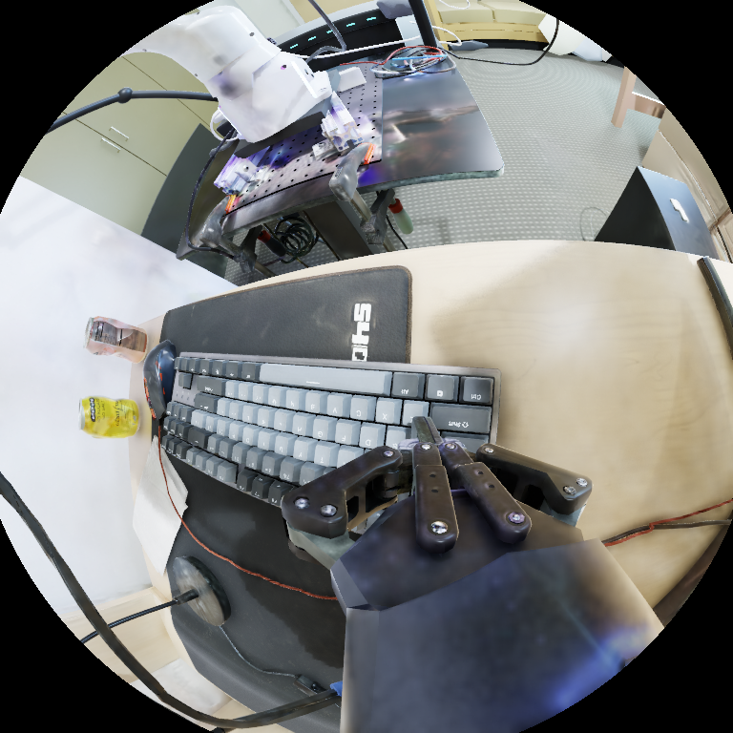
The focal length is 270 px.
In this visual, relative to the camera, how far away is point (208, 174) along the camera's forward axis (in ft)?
1.524

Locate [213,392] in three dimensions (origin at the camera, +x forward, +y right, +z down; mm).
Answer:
(247, -156, 27)

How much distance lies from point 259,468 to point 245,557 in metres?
0.150

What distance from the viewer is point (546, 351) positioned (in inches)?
6.99

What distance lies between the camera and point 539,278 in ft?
0.608

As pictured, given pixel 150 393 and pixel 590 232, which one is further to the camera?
pixel 590 232

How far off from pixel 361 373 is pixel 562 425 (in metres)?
0.158

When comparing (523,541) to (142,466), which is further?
(142,466)

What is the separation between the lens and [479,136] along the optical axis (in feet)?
0.808

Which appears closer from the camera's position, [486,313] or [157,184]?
[486,313]

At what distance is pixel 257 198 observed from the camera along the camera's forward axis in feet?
1.171

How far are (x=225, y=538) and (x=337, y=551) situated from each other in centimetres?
29.0

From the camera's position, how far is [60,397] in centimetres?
40.3

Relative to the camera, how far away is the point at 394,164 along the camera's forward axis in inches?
11.08

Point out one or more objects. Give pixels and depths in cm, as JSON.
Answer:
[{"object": "black mouse", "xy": [161, 388], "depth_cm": 30.2}, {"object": "yellow soda can", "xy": [114, 419], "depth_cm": 31.2}, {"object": "white folded paper", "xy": [147, 522], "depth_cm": 32.4}]

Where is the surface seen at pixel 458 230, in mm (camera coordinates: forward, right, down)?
(1001, 385, -568)

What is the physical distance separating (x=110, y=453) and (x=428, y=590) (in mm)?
952

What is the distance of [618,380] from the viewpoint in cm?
15.1
